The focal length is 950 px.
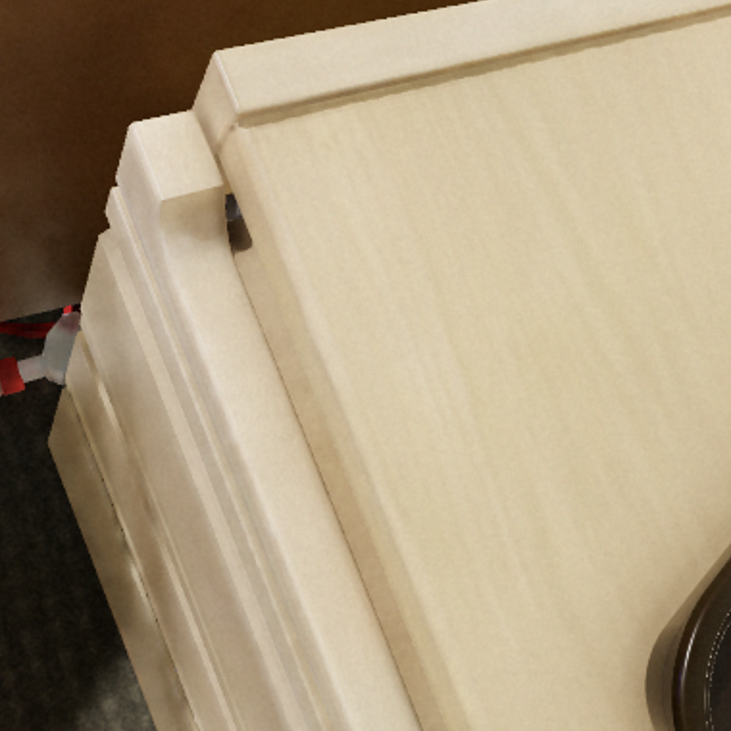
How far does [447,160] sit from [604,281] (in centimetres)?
5.7

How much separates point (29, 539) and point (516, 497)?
0.732 m

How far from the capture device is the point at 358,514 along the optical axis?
0.880 feet

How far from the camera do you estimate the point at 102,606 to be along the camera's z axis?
88.5cm

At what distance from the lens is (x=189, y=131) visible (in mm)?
254

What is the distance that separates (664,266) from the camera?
0.277 m

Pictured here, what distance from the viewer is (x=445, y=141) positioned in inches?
10.21

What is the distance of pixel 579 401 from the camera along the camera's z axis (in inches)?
10.11

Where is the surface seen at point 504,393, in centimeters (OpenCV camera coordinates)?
(3.7, 0.7, 24.9)

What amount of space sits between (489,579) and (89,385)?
0.987 feet

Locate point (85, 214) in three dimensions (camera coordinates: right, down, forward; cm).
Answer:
(-17.8, -9.6, 60.9)

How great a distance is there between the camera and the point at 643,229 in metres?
0.277

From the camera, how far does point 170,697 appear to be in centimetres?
62.8

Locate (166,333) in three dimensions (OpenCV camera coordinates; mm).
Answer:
(-60, -10, 288)

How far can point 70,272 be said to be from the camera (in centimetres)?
71.9
